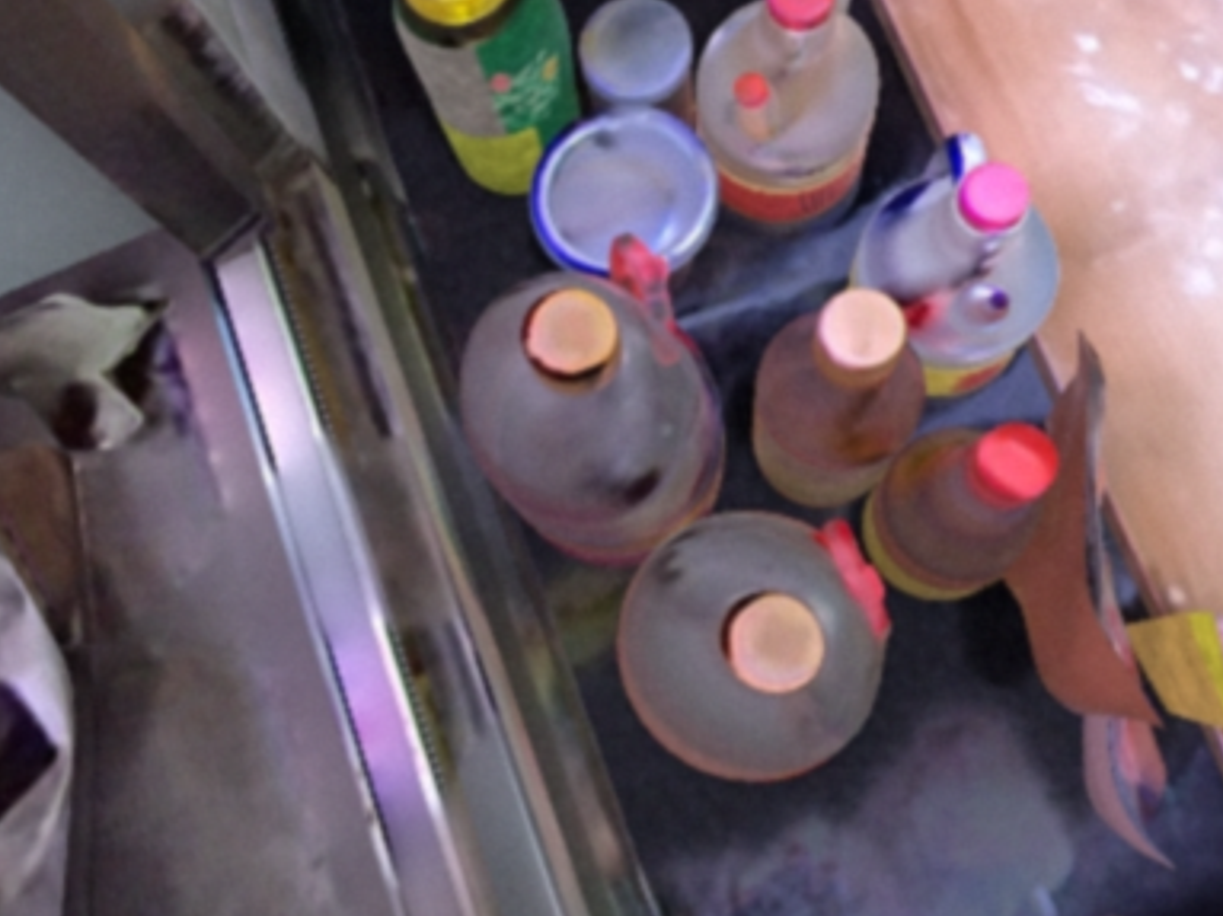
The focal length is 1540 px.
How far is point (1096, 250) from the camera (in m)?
0.781
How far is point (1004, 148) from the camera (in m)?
0.803
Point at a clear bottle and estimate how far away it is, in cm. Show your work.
Location: (822, 81)
Endpoints: (696, 95), (877, 95)
Apparent span = 877 - 696 = 181 px
True span ≈ 8.2 cm
Distance from the camera = focal length * true span / apparent span = 1540 * 8.2 / 181 = 69.8 cm
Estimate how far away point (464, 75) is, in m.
0.707
